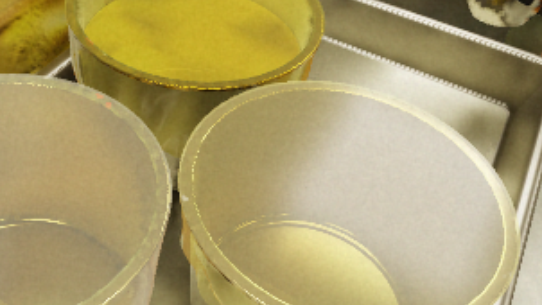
Input: Say the depth of the spot at x=358, y=72. Report lengths in m. A rough figure will do.
Output: 0.68
Input: Can you tell how far the spot at x=173, y=271 is from the camera? Report lengths in m. A rough figure will do.
Output: 0.48
Input: Any idea how far the spot at x=358, y=72 is from the spot at x=390, y=61? Report lengths in m. A rough figure will do.
Output: 0.04
Input: How do the spot at x=390, y=61 and the spot at x=26, y=61 compare, which is closer to the camera?
Output: spot at x=26, y=61
Input: Give me the direct distance from the spot at x=469, y=72 to the spot at x=524, y=115. Report lengths in m. A rough figure will do.
Output: 0.07
Input: Tell me the distance between the camera and the spot at x=524, y=115. Report lengths in m. A rough figure will do.
Output: 0.63
